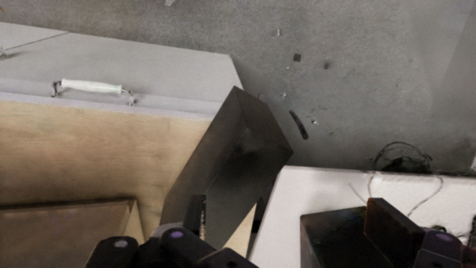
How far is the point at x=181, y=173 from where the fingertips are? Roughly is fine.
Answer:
Around 35 centimeters
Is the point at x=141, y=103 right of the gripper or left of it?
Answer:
Left
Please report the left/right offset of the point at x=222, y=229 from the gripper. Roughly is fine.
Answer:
Left: 4 centimeters
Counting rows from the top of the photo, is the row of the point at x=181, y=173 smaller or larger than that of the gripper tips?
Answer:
Smaller
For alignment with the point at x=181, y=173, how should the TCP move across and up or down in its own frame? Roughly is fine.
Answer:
Left: 11 centimeters, then down: 9 centimeters
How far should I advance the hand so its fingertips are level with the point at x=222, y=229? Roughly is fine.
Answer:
Around 18 centimeters
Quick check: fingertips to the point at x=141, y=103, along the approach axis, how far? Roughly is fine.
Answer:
Around 40 centimeters
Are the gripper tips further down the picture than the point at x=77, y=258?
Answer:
No
